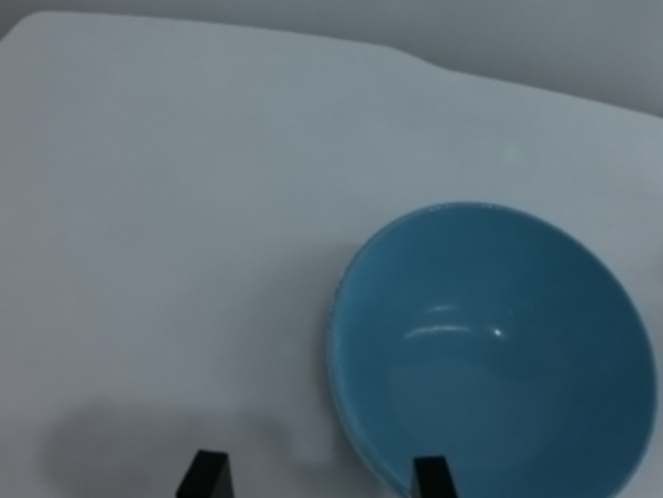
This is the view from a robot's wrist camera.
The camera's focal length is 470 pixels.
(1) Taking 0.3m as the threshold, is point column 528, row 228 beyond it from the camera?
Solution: no
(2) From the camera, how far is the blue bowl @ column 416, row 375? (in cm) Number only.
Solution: 22.7
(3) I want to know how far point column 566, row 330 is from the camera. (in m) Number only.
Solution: 0.224
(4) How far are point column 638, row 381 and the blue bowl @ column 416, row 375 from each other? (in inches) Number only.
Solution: 4.3
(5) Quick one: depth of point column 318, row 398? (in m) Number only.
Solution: 0.221
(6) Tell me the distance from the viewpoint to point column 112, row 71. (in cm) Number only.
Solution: 33.3
